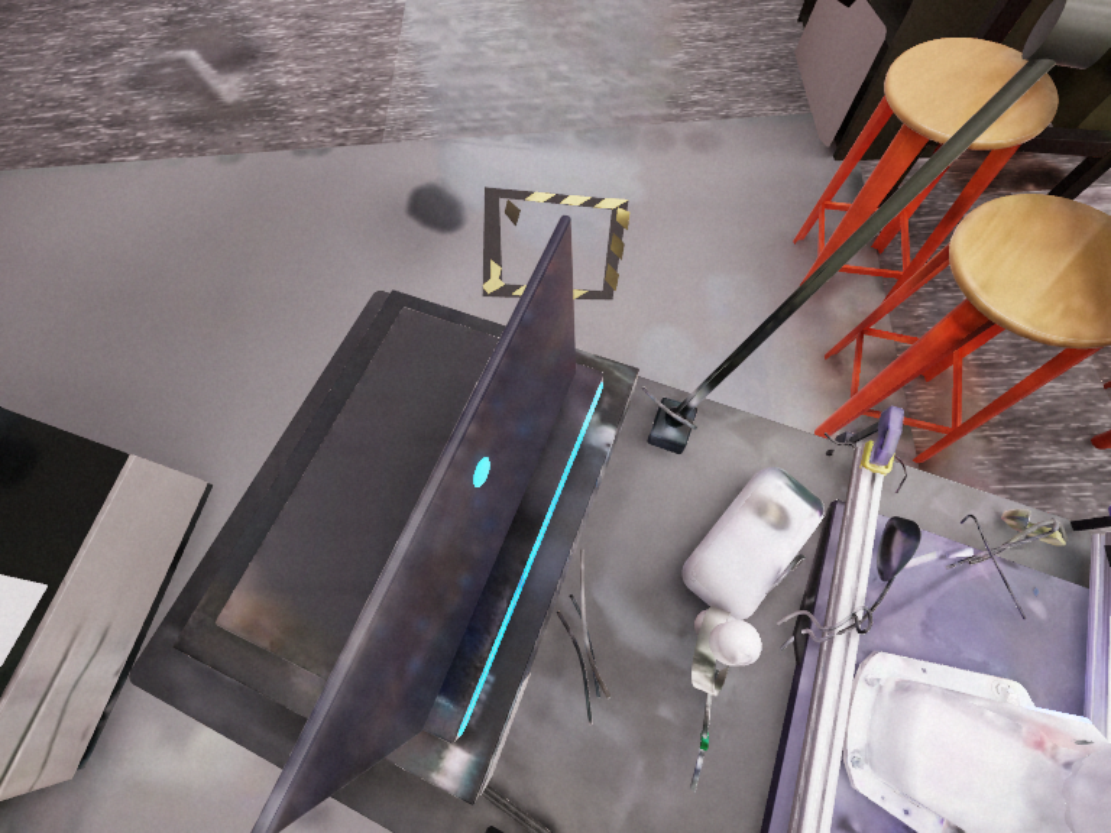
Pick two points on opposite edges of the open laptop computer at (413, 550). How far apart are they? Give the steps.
Actual size ≈ 36.4 cm
Edge pixels: (269, 794), (572, 285)
Size in pixels = √((572 − 269)² + (794 − 285)²) = 592 px
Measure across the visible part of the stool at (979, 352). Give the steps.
Actual size ≈ 35.7 cm
Edge pixels: (924, 264), (1012, 404)
Size in pixels = √((1012 − 924)² + (404 − 264)²) = 165 px
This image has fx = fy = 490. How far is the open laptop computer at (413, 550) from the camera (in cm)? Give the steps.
Depth = focal length × actual size / size in pixels = 490 × 36.4 / 592 = 30.1 cm
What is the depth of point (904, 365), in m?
1.096
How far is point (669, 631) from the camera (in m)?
0.587
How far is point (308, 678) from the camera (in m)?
0.502
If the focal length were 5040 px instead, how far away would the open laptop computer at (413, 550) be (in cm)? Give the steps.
Depth = focal length × actual size / size in pixels = 5040 × 36.4 / 592 = 309.9 cm
